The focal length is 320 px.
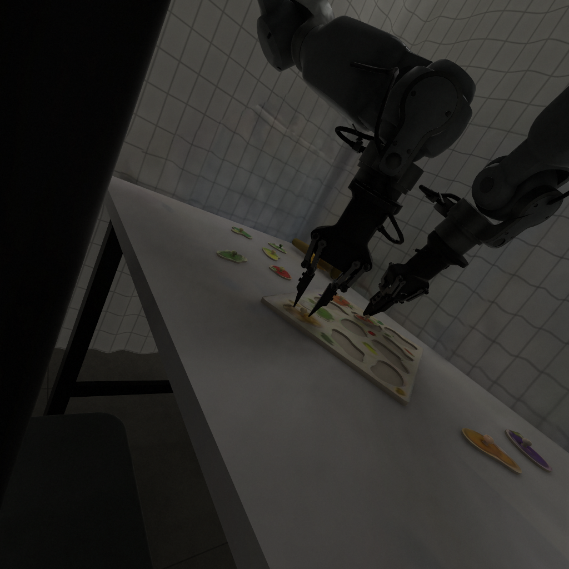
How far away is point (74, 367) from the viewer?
822mm

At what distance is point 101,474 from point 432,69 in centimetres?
84.2

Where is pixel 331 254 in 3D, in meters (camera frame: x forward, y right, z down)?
(0.429, 0.063, -0.040)

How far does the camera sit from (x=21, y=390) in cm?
29.2

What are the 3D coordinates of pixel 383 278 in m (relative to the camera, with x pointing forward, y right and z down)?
(0.575, 0.179, -0.010)

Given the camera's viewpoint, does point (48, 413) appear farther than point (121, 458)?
Yes

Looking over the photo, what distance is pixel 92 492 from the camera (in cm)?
59.7

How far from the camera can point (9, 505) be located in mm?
523

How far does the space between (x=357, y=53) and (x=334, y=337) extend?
1.234 ft

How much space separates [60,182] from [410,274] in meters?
0.49

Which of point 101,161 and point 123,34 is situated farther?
point 101,161

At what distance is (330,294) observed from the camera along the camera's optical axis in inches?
17.71

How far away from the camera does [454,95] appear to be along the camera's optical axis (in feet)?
1.01

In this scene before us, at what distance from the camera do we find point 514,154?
413 millimetres

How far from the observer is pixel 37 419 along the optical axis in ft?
2.19

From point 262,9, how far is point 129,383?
3.182 feet
